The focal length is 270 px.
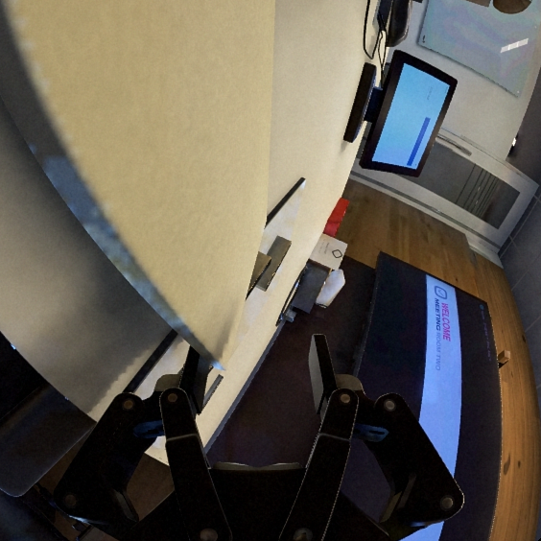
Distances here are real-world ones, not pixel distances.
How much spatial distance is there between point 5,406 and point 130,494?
0.62 m

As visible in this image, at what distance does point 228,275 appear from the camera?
111 mm

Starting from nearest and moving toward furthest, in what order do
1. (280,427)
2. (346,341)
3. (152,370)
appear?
(152,370), (280,427), (346,341)

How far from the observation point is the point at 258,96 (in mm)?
91

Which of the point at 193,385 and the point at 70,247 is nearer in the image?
the point at 70,247

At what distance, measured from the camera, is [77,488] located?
52 mm

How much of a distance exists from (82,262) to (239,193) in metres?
0.06

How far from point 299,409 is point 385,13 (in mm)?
1060

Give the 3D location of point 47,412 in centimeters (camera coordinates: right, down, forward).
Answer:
(-15.6, 10.3, 12.7)

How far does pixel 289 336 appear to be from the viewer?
0.96 meters

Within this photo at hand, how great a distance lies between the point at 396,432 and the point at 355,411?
0.062 feet

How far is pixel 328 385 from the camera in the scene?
0.11 meters

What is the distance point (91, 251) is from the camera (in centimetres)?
7.3

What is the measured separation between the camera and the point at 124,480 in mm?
75

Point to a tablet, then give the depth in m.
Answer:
(406, 103), 0.409 m

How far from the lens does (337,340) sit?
3.239ft

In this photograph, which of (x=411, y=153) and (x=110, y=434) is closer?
(x=110, y=434)

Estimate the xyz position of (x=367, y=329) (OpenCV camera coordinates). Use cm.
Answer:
(35.1, 21.3, 92.0)
